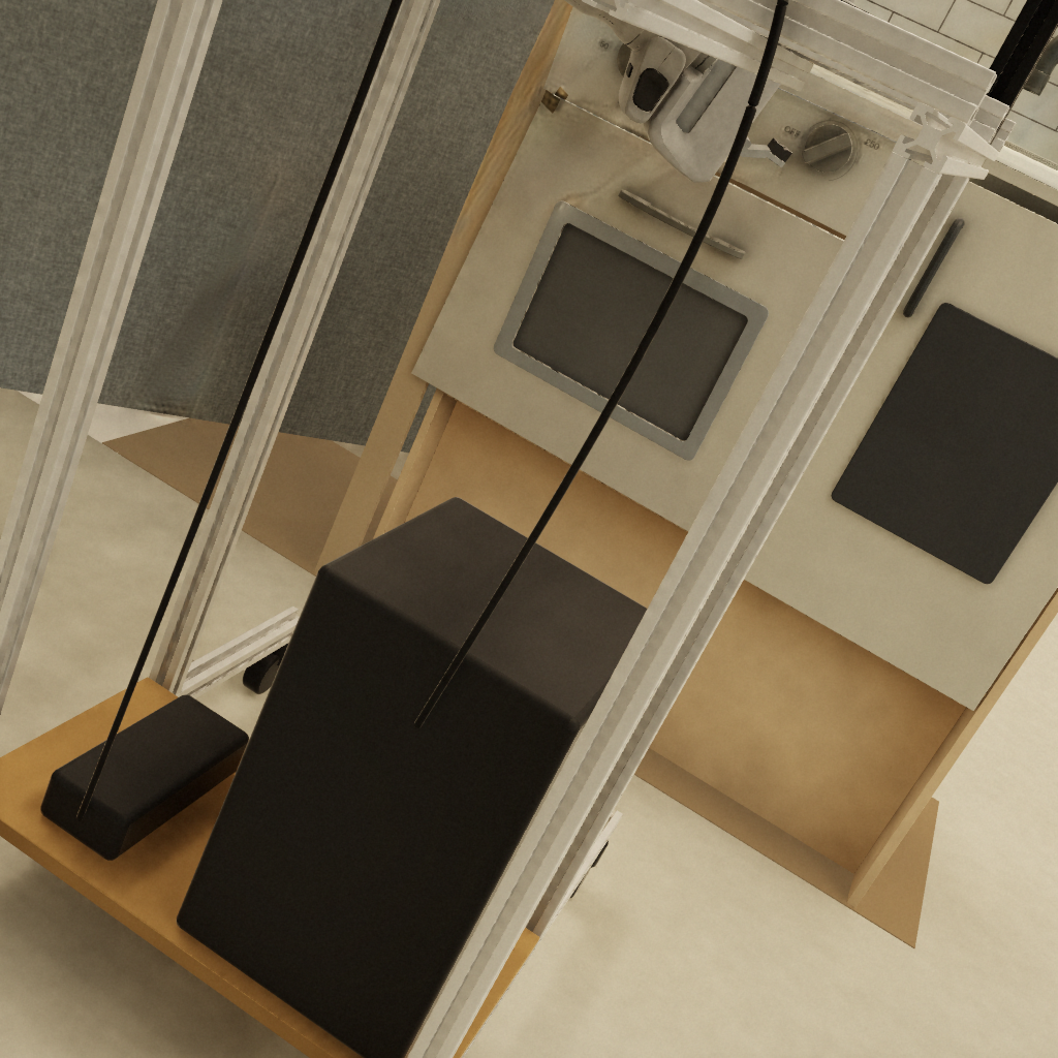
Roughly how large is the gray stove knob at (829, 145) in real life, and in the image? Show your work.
Physical size ≈ 3.9 cm
Endpoints: (817, 170), (839, 126)
Size in the image = √((839 − 817)² + (170 − 126)²) = 49 px
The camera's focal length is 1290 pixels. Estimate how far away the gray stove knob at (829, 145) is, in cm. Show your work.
Distance = focal length × physical size ÷ size in the image = 1290 × 3.9 ÷ 49 = 102.7 cm
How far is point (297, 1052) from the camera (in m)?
0.84
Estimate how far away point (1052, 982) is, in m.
1.30
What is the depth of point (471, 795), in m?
0.67
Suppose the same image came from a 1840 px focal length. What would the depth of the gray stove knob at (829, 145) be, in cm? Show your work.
Distance = focal length × physical size ÷ size in the image = 1840 × 3.9 ÷ 49 = 146.4 cm
